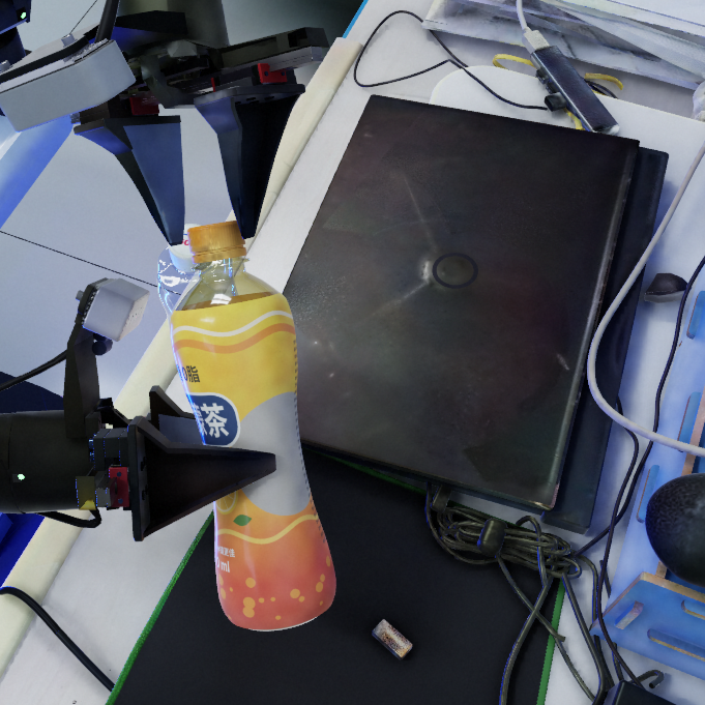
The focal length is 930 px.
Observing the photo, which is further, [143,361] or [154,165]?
[143,361]

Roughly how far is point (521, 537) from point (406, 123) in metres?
0.39

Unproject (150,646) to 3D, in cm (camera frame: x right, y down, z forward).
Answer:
(-13.5, 19.6, 60.5)

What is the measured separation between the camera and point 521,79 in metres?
0.90

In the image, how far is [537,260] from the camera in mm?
748

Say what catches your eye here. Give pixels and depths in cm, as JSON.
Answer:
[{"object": "iced tea bottle", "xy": [259, 585], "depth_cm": 50.4}, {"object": "dark usb hub", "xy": [577, 94], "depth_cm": 87.5}, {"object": "black laptop", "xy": [470, 334], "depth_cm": 71.2}]

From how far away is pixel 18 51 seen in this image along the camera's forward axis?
907 millimetres

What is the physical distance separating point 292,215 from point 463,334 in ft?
0.85

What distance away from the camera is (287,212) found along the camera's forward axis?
897mm

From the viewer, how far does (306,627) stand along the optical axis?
2.019 feet

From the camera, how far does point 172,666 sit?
599 millimetres

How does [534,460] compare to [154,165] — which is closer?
[154,165]

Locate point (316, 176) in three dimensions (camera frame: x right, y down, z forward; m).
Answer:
(-0.036, -0.173, 0.922)

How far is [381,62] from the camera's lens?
1.01 meters

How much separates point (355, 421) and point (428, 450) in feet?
0.19

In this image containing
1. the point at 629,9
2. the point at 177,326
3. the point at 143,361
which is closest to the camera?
the point at 177,326

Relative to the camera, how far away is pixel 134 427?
18.08 inches

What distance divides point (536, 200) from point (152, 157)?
0.38 metres
